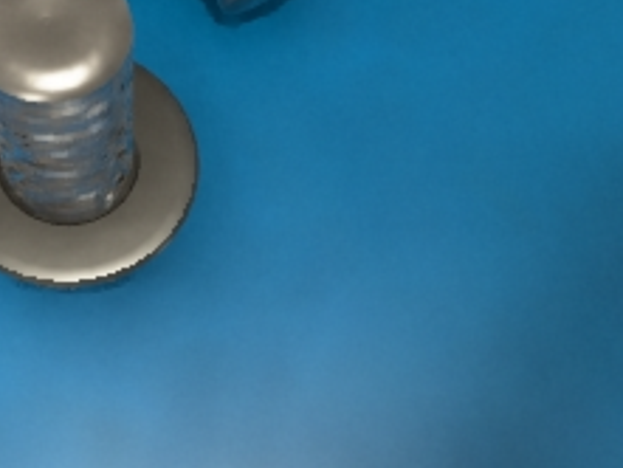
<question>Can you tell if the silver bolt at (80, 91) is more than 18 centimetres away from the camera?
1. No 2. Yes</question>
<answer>1</answer>
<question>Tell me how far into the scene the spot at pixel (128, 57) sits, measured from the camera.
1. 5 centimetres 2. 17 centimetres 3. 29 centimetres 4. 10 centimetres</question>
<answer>4</answer>
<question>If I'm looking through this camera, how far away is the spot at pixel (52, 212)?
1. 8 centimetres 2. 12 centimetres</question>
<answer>2</answer>
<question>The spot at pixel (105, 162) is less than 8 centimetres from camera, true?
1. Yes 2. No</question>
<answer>2</answer>
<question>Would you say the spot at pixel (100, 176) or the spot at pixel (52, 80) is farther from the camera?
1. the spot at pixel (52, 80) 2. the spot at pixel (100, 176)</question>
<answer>2</answer>
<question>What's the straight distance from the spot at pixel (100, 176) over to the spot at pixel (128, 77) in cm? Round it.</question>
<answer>2 centimetres.</answer>
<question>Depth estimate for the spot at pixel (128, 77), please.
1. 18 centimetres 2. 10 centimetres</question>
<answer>2</answer>
